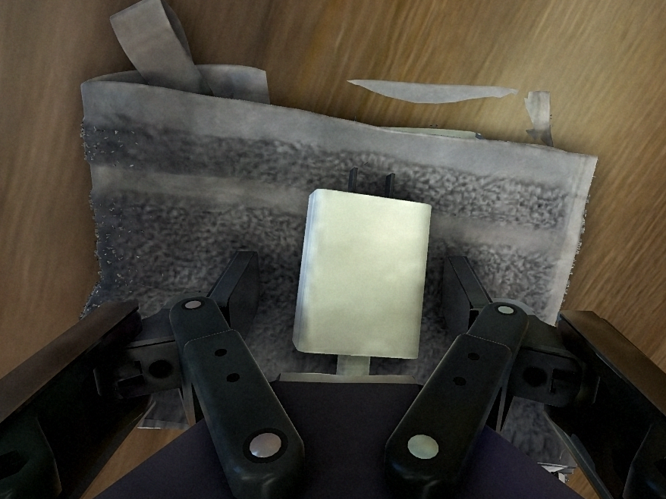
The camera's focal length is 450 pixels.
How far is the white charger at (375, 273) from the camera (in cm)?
13.8
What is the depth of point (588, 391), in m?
0.11
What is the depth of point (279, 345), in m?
0.16
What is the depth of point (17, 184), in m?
0.17
